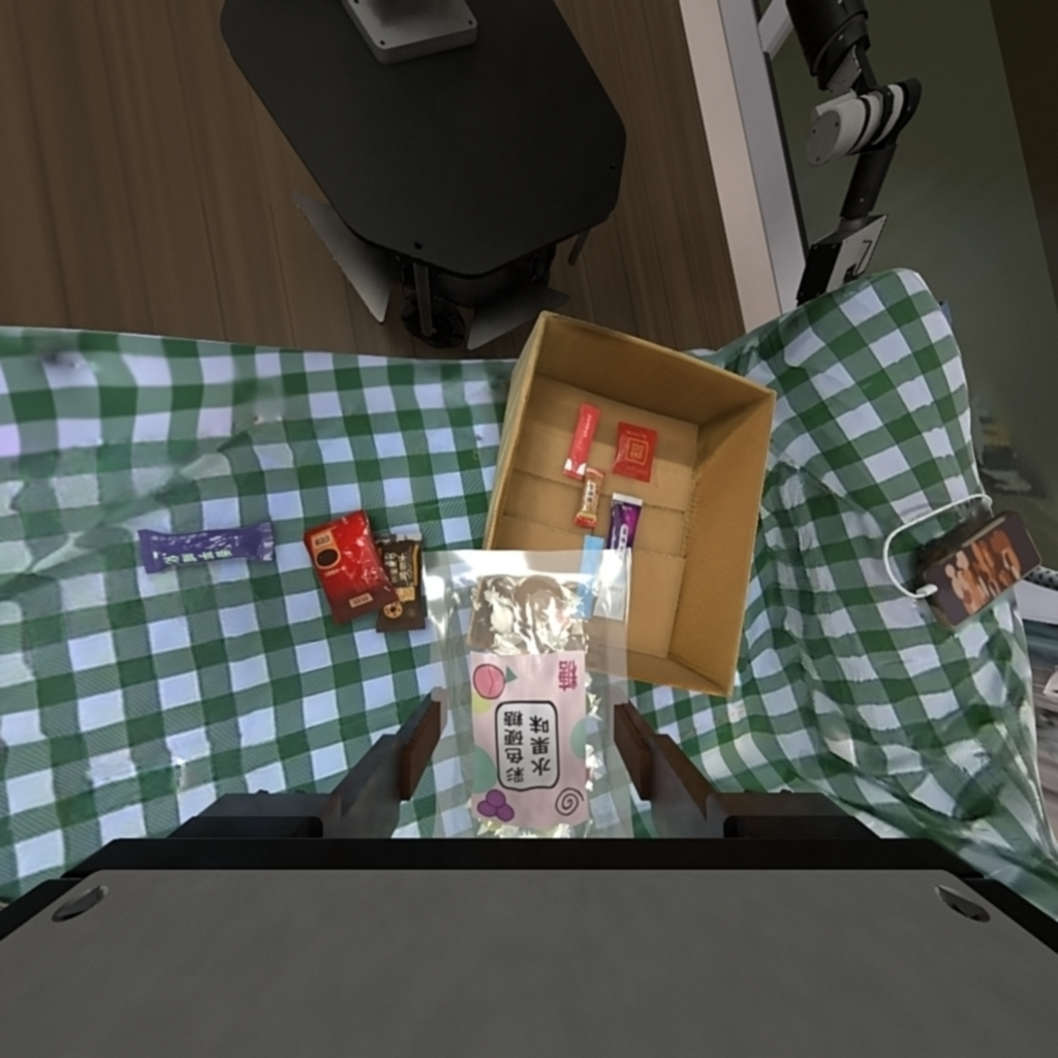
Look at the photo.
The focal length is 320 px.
the large red drink packet at (343, 547) how wide
Use centimeters. Answer: Roughly 6.9 cm.
How far away does the smartphone sit from the point where this was shot? Use centimeters. Answer: Roughly 35.2 cm.
Depth to the purple wrapped bar, please. Use centimeters. Answer: Roughly 30.7 cm.
